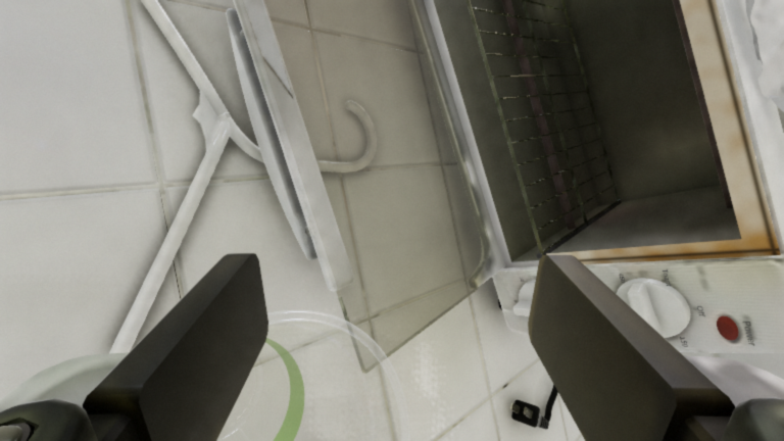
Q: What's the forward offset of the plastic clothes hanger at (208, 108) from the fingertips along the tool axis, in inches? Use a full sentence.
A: The approach-axis offset between the TCP and the plastic clothes hanger at (208, 108) is 5.6 inches.
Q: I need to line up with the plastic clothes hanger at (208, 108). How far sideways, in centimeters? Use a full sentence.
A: The off-center distance of the plastic clothes hanger at (208, 108) from the gripper centerline is 10.9 centimeters left.
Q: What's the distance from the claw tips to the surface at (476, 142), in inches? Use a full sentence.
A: The separation between the fingertips and the surface at (476, 142) measures 9.4 inches.
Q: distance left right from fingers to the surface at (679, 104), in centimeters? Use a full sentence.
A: The lateral offset of the surface at (679, 104) from the gripper fingertips is 28.7 centimeters right.
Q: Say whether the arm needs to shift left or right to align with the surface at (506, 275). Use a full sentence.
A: From the hand's current position, the surface at (506, 275) is to the right.
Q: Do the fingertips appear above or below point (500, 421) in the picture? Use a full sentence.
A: The fingertips appear above point (500, 421) in the picture.
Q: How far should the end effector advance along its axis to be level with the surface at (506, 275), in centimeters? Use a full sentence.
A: Measured along the approach axis, the fingertips are short of the surface at (506, 275) by 19.4 centimeters.
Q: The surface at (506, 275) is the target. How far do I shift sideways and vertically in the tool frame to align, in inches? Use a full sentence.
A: In gripper coordinates, pointing the fingers straight at the surface at (506, 275) calls for a shift of 3.9 inches right and 4.3 inches down.
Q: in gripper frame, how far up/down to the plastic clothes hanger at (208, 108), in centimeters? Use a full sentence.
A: In the gripper's own frame, the vertical correction needed to align with the plastic clothes hanger at (208, 108) is 3.2 centimeters up.
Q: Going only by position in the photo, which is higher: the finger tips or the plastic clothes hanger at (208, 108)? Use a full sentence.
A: In the photo, the plastic clothes hanger at (208, 108) appears higher than the finger tips.
